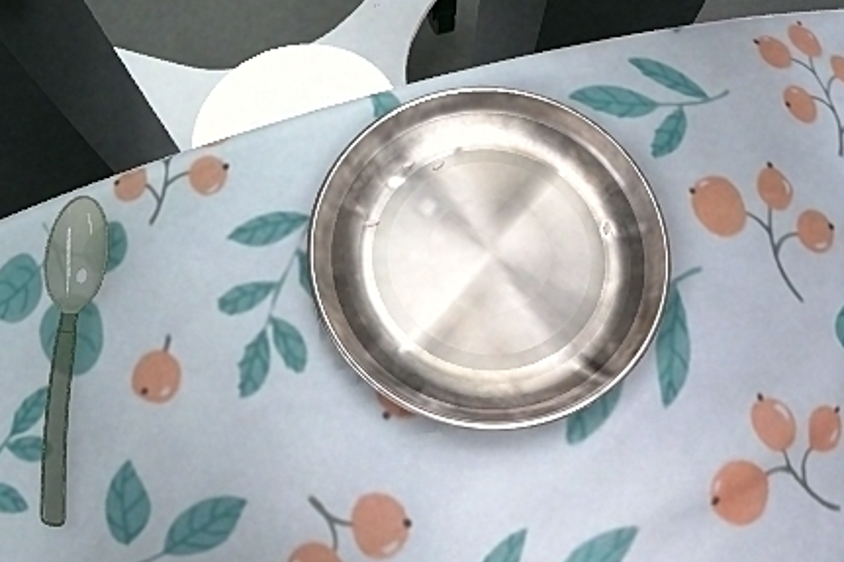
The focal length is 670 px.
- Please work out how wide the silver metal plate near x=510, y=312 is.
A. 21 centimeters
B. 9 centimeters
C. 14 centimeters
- C.
